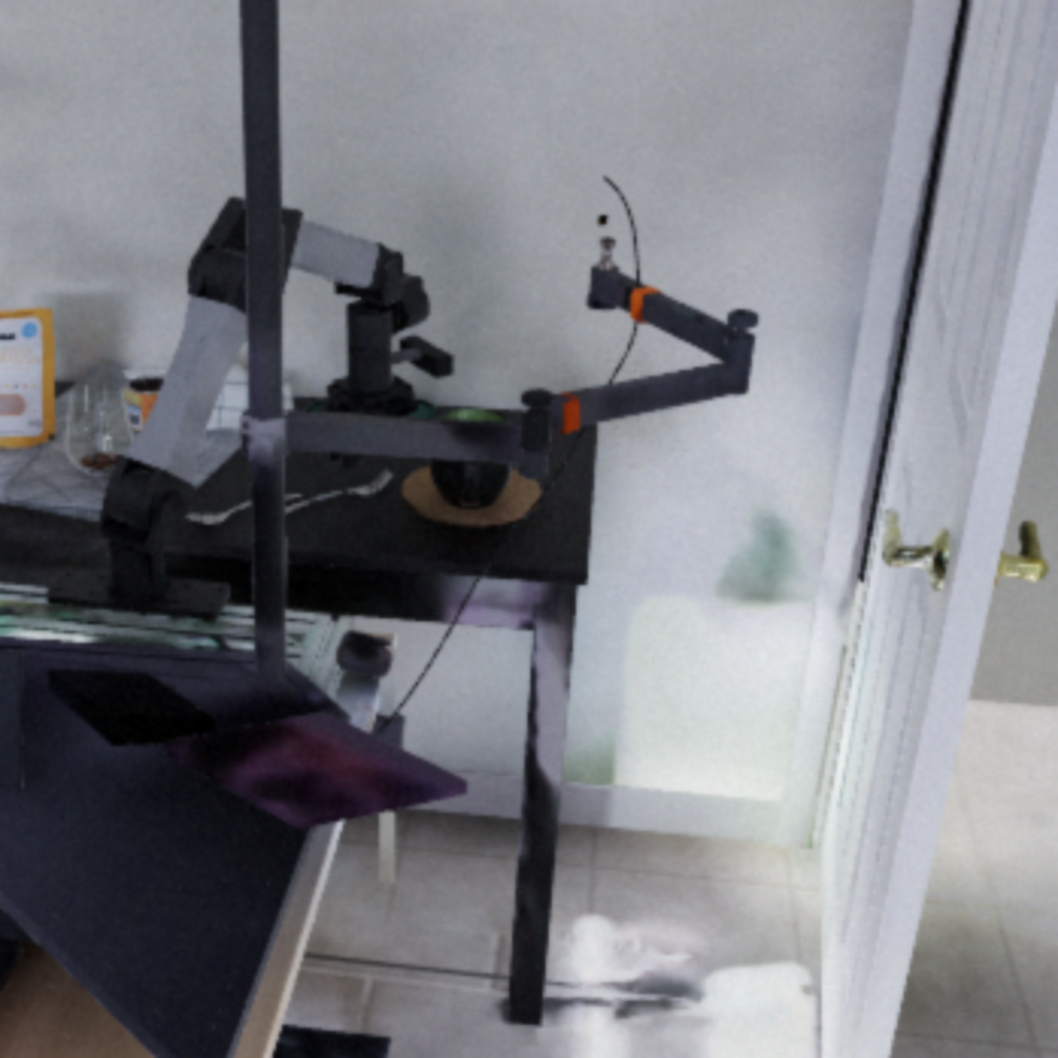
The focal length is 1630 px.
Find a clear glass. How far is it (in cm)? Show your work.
Pixel: (98, 431)
Endpoints: (98, 385), (98, 475)
Size in the image = 475 - 385 = 90 px
True size: about 12.6 cm
Distance = focal length * true size / size in the image = 1630 * 12.6 / 90 = 228.2 cm
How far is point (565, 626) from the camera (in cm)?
201.3
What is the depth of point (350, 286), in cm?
204.3
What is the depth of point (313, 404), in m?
2.401
